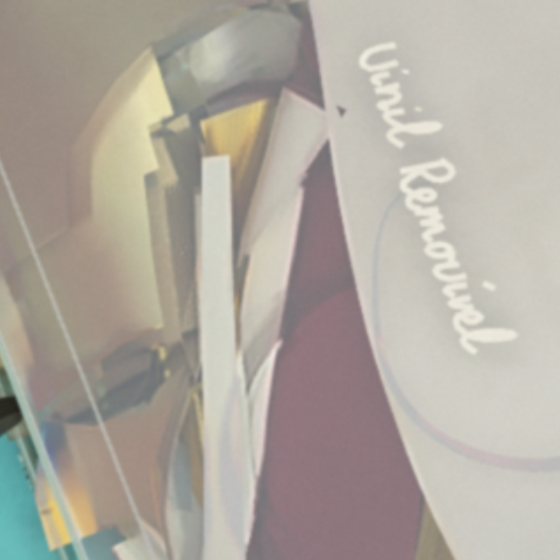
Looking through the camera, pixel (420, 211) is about 1071mm away.
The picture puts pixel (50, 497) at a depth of 1071mm.
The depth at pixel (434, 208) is 1072mm.
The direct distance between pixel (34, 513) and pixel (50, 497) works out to 29mm.
